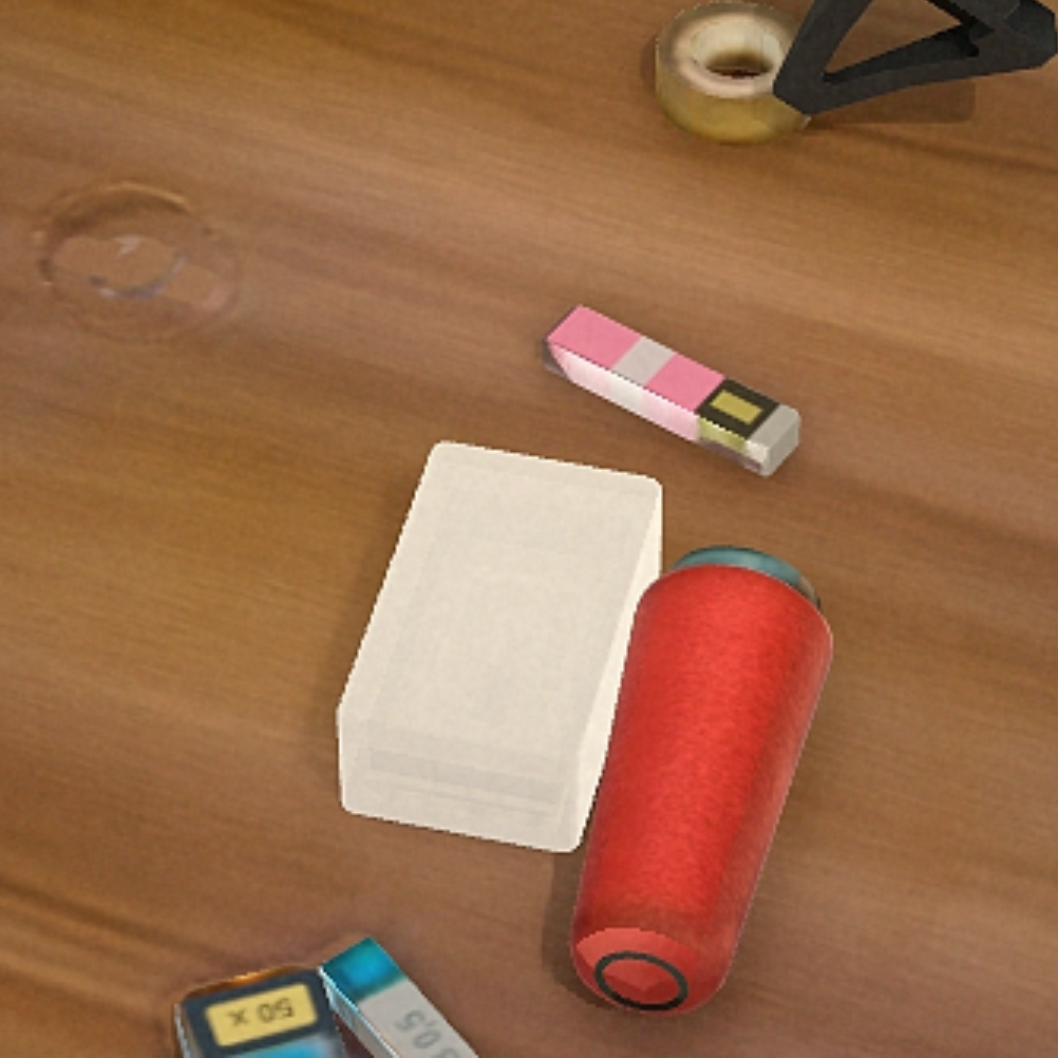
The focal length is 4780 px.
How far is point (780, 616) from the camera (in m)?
1.19
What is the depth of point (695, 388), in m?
1.29
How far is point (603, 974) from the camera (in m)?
1.14
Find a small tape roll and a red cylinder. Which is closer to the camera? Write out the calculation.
Small tape roll: at (726, 99), depth ≈ 136.6 cm
Red cylinder: at (701, 704), depth ≈ 116.9 cm
Comparison: 116.9 < 136.6
Closer to the camera: red cylinder
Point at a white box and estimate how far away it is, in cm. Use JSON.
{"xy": [457, 749], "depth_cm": 117.3}
